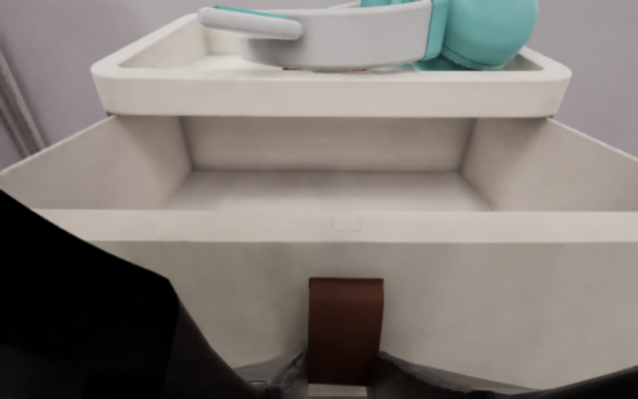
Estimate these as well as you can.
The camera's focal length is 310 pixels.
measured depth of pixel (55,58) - 48.1 cm
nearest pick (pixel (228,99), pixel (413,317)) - pixel (413,317)
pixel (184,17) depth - 28.9 cm
